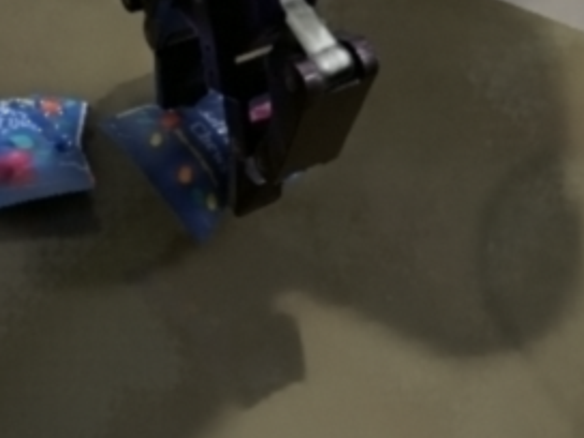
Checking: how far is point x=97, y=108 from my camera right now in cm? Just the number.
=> 44.3
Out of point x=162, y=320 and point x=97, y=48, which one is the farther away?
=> point x=97, y=48
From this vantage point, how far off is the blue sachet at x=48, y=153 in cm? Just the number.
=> 40.0
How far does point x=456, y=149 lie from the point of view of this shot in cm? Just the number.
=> 43.6
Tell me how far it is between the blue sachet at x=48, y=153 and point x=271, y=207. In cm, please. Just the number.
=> 10.5
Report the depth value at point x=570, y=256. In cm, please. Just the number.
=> 39.6
